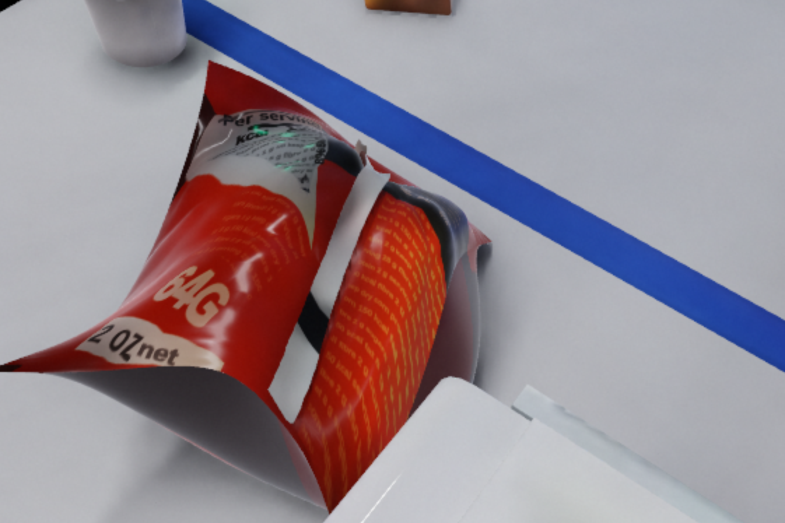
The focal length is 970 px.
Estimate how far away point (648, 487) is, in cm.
18.1
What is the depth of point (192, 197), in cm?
31.5
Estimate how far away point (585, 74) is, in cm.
46.7
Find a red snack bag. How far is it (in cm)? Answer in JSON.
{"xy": [259, 351], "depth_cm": 26.3}
